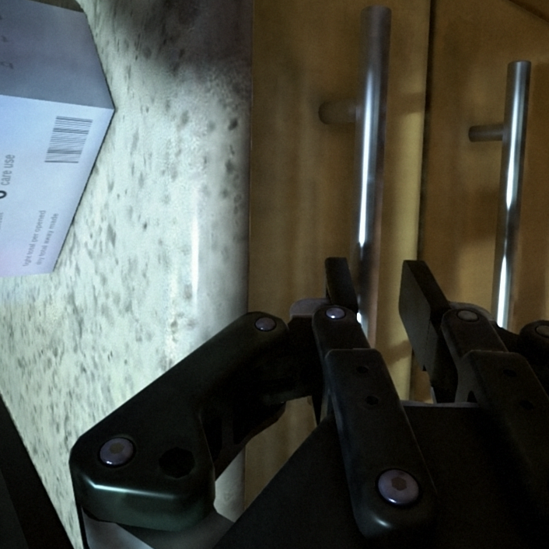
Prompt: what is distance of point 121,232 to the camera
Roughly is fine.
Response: roughly 0.17 meters

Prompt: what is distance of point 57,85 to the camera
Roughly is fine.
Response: roughly 0.16 meters

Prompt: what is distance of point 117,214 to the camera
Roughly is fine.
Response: roughly 0.17 meters

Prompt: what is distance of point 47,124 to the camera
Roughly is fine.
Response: roughly 0.16 meters

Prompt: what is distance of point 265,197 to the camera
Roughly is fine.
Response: roughly 0.18 meters

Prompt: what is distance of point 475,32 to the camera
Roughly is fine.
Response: roughly 0.25 meters

